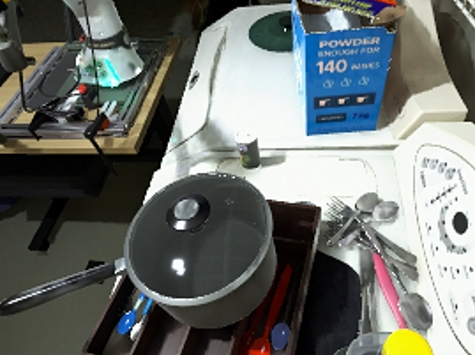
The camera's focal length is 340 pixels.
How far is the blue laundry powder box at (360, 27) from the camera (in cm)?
64.7
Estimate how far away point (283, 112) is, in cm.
84.7
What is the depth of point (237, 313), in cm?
45.2
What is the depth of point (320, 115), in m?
0.741
